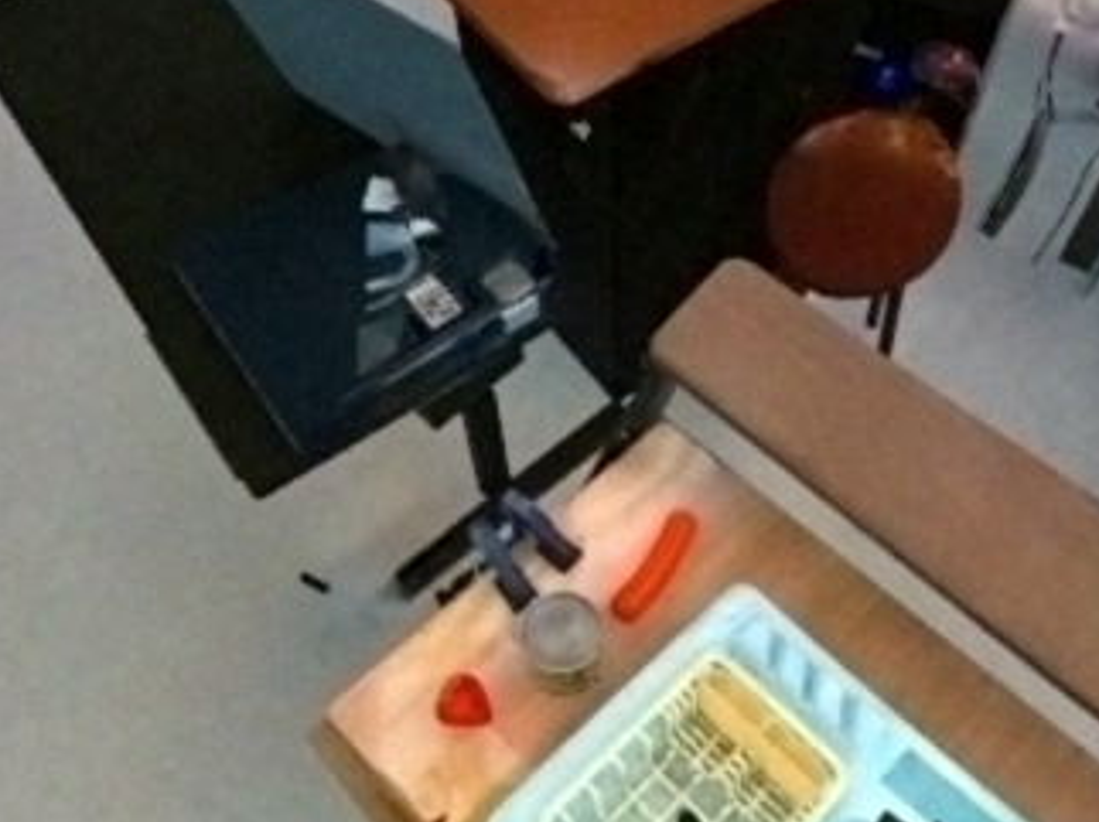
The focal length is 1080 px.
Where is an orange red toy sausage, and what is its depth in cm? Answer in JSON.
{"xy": [677, 544], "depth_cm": 86.7}
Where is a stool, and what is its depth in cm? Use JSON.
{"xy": [858, 216], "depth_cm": 146.6}
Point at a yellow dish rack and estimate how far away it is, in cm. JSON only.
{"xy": [749, 728], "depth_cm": 72.7}
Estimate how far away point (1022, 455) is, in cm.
81.8
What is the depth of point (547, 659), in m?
0.797
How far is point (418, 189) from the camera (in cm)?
118.0
